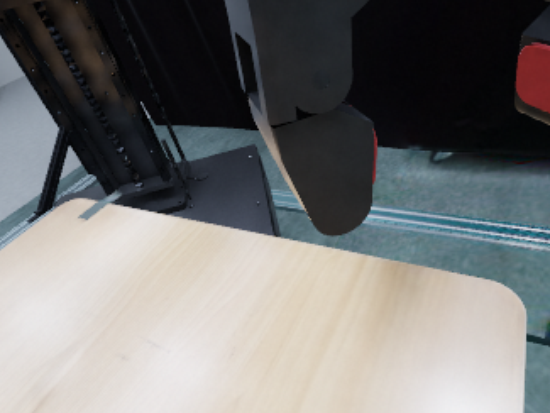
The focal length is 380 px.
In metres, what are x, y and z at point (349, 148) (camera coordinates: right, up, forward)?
(0.027, 0.020, 0.131)

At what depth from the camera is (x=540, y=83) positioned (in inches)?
6.55

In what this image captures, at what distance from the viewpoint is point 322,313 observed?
32.8cm

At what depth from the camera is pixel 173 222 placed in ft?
1.584

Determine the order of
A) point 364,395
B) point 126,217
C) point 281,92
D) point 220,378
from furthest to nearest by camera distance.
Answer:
point 126,217 → point 220,378 → point 364,395 → point 281,92

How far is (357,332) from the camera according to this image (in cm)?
30.7

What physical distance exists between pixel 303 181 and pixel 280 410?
0.690ft

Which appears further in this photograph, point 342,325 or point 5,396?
point 5,396

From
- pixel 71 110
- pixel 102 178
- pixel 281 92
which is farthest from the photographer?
pixel 102 178

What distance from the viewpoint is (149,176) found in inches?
34.13

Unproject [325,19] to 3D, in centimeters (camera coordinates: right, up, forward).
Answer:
(1.5, 5.2, 10.3)

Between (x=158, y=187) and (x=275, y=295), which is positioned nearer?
(x=275, y=295)

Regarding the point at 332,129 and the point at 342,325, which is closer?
the point at 332,129

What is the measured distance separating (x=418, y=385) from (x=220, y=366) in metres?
0.152

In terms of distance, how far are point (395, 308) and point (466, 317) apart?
0.178 feet

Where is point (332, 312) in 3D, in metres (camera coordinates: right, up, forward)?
(0.052, -0.090, 0.327)

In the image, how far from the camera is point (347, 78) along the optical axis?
4.51 inches

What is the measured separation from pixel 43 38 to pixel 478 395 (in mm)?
797

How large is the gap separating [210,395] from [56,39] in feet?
2.068

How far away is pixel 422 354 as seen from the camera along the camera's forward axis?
280 millimetres

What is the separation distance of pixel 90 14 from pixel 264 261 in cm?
53.3

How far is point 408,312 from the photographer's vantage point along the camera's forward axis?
0.308 meters

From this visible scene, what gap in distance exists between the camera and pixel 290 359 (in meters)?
0.305
